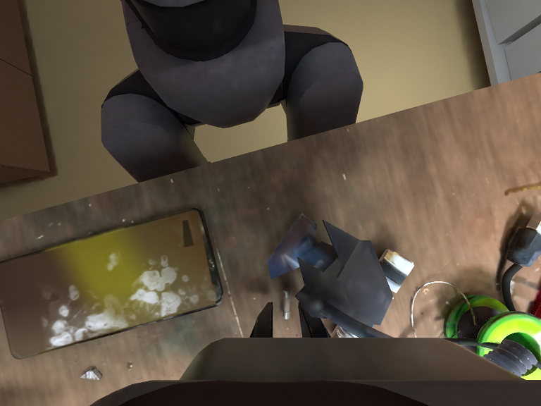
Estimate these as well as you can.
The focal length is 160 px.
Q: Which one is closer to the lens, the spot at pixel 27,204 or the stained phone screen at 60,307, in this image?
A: the stained phone screen at 60,307
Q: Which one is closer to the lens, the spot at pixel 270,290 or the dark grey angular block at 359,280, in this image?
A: the dark grey angular block at 359,280
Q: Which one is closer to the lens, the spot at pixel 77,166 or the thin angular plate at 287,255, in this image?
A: the thin angular plate at 287,255
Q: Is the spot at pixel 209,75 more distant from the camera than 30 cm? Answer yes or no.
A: no
